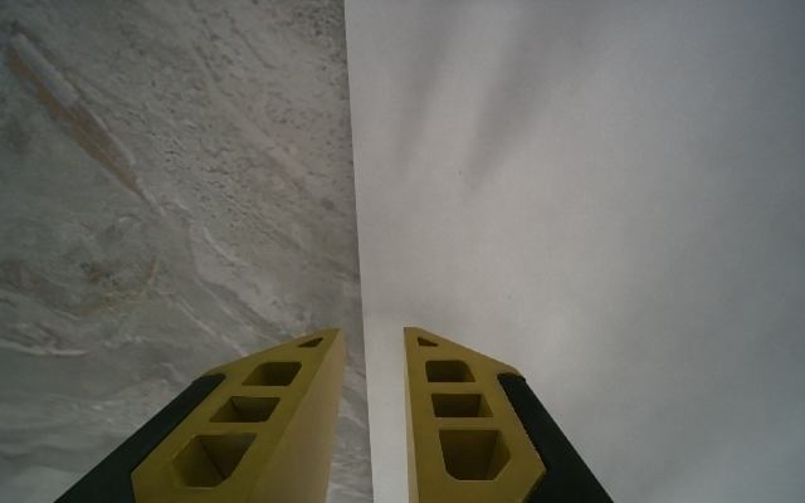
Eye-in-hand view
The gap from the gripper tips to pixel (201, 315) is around 6.8 cm.
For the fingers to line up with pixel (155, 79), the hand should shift 6.1 cm to the left.
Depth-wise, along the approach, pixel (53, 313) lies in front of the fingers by 1.7 cm.
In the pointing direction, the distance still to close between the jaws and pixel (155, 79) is 3.0 cm.
